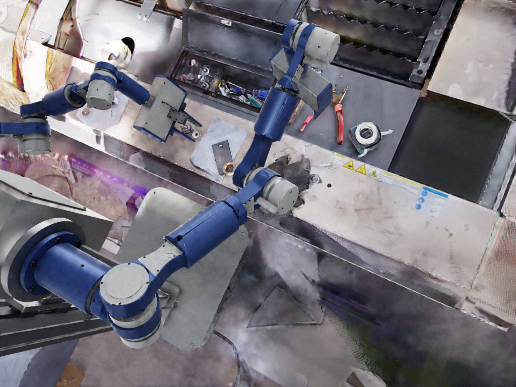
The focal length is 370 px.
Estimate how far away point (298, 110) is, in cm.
108.0
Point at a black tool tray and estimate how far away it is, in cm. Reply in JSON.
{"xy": [238, 79], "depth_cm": 127.0}
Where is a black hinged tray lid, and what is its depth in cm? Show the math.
Location: (261, 44)
Edge pixels: (224, 63), (235, 21)
Apparent size = √((235 − 224)² + (63 − 21)²) = 43 px
True size ≈ 13.5 cm
Distance from the camera = focal length × true size ÷ apparent size = 370 × 13.5 ÷ 43 = 116.2 cm
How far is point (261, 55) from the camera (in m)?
1.131
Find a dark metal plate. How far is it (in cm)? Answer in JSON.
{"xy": [223, 158], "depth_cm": 108.9}
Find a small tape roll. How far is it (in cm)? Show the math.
Location: (369, 141)
Edge pixels: (355, 133), (377, 133)
Apparent size = 377 − 355 = 22 px
True size ≈ 5.6 cm
Distance from the camera = focal length × true size ÷ apparent size = 370 × 5.6 ÷ 22 = 94.2 cm
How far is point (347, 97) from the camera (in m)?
1.075
